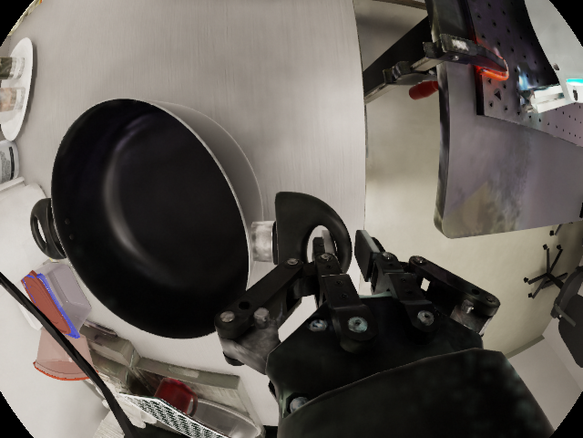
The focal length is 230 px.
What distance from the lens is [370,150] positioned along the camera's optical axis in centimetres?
109.5

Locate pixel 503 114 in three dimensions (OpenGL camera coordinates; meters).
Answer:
(0.222, 0.109, -0.154)

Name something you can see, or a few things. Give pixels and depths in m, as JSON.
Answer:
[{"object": "gray tray", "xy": [205, 387], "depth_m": 0.429}, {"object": "food container", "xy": [66, 282], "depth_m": 0.305}, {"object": "black pot", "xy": [168, 185], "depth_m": 0.256}]

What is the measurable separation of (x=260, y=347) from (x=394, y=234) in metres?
1.328

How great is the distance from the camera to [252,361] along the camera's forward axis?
7.6cm

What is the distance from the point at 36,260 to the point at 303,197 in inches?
18.98

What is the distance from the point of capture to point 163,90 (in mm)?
216

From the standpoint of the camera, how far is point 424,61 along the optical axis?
0.164 m

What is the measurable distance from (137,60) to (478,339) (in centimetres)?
38.6

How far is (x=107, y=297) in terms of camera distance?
214mm

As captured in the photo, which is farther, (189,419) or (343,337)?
(189,419)

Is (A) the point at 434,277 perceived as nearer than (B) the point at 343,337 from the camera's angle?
No

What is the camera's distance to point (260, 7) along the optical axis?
0.179m

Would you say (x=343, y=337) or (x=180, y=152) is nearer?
(x=343, y=337)

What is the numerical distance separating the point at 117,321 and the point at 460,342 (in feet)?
1.866

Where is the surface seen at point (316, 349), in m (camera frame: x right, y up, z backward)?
(0.008, -0.043, -0.068)

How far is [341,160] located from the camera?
0.240 m

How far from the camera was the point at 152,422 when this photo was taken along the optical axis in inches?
18.00
